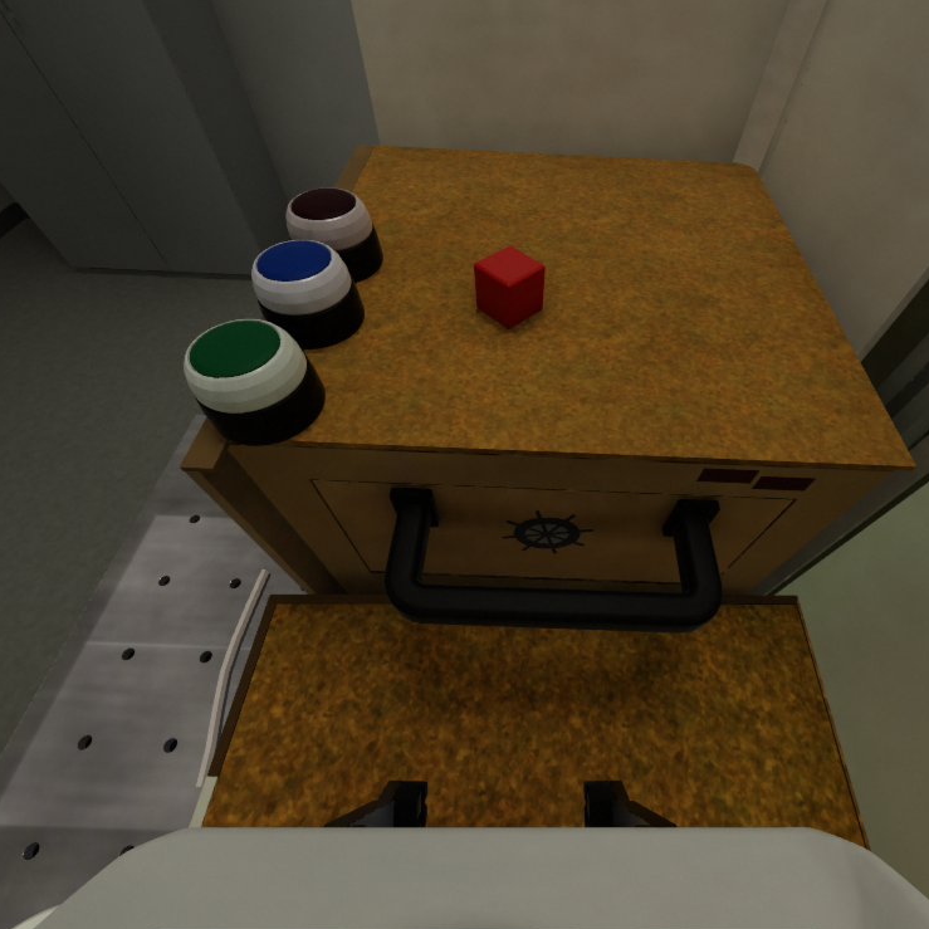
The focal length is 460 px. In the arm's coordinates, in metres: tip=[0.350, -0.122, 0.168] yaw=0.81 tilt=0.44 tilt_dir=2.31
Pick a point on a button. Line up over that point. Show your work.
Button: at (260, 415)
Going straight down, the gripper lands at: (508, 794)
Offset right in the image ≈ -0.136 m
Offset up in the image ≈ 0.172 m
Image right, in the arm's axes = (cos(yaw), sin(yaw)) = (cos(0.81), sin(0.81)) = (0.689, 0.724)
Image up, in the arm's axes = (-sin(yaw), cos(yaw)) = (-0.724, 0.689)
Move = offset right · image right + offset up · image up = -0.136 · (0.689, 0.724) + 0.172 · (-0.724, 0.689) = (-0.218, 0.020) m
New position = tip + move = (0.350, -0.122) + (-0.218, 0.020) = (0.132, -0.102) m
Distance to move = √((-0.218)² + 0.020²) = 0.219 m
Lined up already (within 0.02 m)? 0.219 ≥ 0.02, so no
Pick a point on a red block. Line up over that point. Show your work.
Red block: at (509, 268)
Going straight down, the gripper lands at: (508, 794)
Offset right in the image ≈ -0.005 m
Offset up in the image ≈ 0.296 m
Image right, in the arm's axes = (cos(yaw), sin(yaw)) = (cos(0.81), sin(0.81)) = (0.689, 0.724)
Image up, in the arm's axes = (-sin(yaw), cos(yaw)) = (-0.724, 0.689)
Move = offset right · image right + offset up · image up = -0.005 · (0.689, 0.724) + 0.296 · (-0.724, 0.689) = (-0.218, 0.200) m
New position = tip + move = (0.350, -0.122) + (-0.218, 0.200) = (0.132, 0.078) m
Distance to move = √((-0.218)² + 0.200²) = 0.296 m
Lined up already (within 0.02 m)? 0.296 ≥ 0.02, so no
